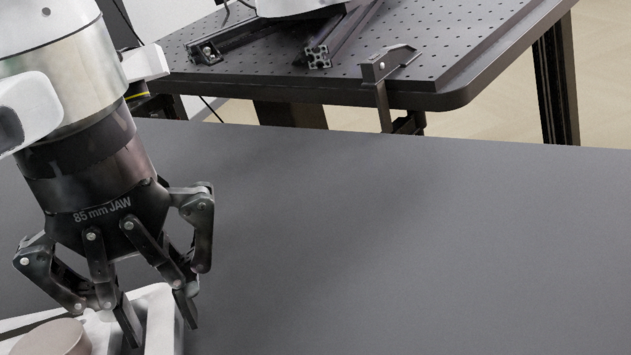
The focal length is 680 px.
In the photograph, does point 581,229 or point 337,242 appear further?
point 337,242

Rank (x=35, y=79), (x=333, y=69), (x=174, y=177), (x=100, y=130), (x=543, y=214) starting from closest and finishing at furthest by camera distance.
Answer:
(x=35, y=79), (x=100, y=130), (x=543, y=214), (x=174, y=177), (x=333, y=69)

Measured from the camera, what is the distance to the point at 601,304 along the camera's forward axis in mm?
429

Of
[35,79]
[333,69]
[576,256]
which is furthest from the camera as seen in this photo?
[333,69]

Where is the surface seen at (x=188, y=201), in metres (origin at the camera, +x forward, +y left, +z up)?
(0.449, 0.084, -0.016)

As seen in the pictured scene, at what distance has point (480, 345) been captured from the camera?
16.75 inches

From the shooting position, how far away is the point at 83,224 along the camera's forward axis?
44.2 cm

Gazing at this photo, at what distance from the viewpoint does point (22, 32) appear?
0.357 meters

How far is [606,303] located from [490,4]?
0.590 metres

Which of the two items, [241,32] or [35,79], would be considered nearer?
[35,79]

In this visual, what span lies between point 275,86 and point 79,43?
52.3 centimetres

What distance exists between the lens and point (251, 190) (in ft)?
2.303

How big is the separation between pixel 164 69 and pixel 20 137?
0.488ft

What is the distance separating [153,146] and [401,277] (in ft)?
1.593

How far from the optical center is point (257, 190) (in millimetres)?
698

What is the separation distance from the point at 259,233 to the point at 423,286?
0.183 meters

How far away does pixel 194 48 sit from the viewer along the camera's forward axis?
101.0cm

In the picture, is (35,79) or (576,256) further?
(576,256)

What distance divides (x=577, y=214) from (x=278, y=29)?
659 millimetres

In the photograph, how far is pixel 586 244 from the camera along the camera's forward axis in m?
0.486

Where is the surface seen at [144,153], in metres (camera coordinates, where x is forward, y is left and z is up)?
(0.437, 0.109, 0.016)

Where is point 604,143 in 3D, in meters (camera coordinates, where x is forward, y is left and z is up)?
(2.059, -0.872, 0.101)

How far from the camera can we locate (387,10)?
40.26 inches
